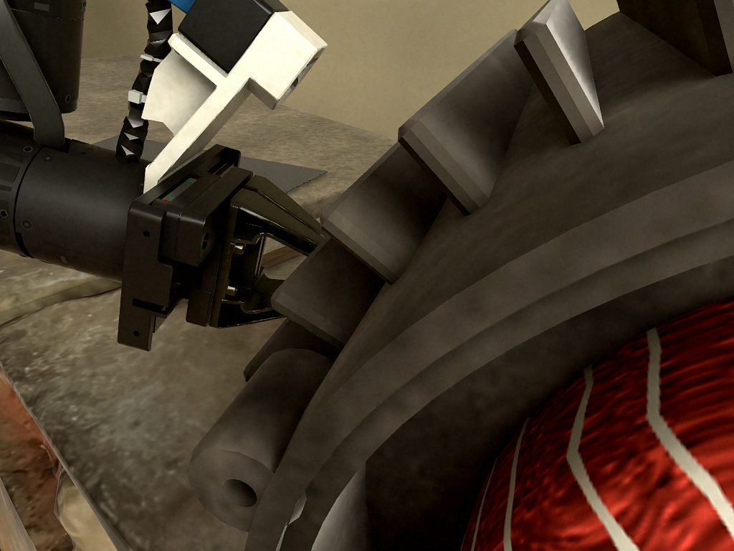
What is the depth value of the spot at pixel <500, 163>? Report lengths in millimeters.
98

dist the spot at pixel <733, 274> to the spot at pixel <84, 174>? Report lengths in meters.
0.232

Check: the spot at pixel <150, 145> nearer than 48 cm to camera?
No

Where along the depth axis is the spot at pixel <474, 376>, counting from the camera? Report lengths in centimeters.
11.3

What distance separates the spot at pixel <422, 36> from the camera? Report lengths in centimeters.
77.7

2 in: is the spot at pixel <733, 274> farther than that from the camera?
Yes

